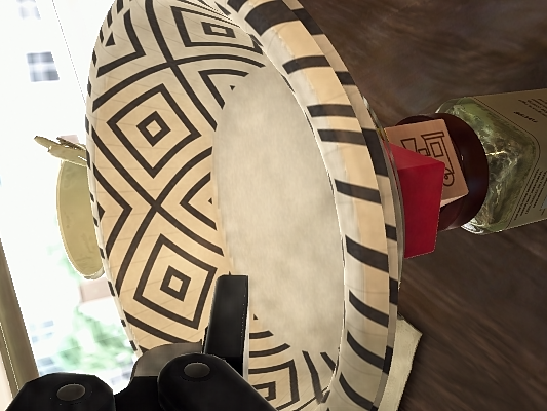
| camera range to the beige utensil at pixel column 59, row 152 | 44 cm |
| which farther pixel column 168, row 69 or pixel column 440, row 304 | Pixel column 440, row 304 |
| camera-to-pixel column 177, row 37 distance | 23 cm |
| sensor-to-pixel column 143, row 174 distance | 27 cm |
